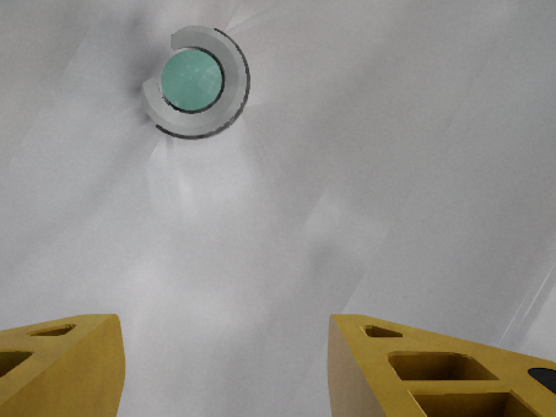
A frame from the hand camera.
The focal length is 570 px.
Estimate the camera's range to the point at (420, 265). Round it.
=> approximately 0.25 m
How far is the point at (119, 266) from the point at (378, 79)? Round it.
=> approximately 0.17 m
What is the distance between the camera and the point at (119, 266)? Round it.
=> approximately 0.30 m
In this picture, how far from the camera is the point at (378, 79)? Round it.
=> approximately 0.31 m
Less than 0.7 m from the camera: is that where the point at (302, 195) is? Answer yes or no.
=> yes
Depth to the point at (290, 95), please. Round it.
=> approximately 0.31 m
